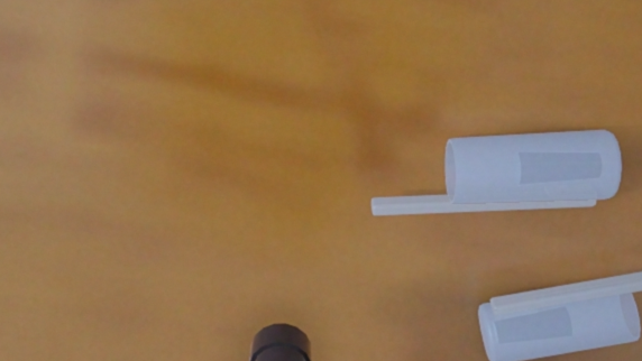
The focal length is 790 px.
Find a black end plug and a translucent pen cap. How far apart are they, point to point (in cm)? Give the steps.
Black end plug: at (277, 357), depth ≈ 11.1 cm
Translucent pen cap: at (555, 156), depth ≈ 11.5 cm
Difference in the image plane ≈ 4.9 cm
Depth difference = 11.5 - 11.1 = 0.4 cm
Straight-line distance = √(difference in the image plane² + depth difference²) = √(4.9² + 0.4²) = 4.9 cm
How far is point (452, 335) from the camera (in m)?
0.142
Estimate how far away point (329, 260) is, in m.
0.135
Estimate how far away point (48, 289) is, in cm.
14.0
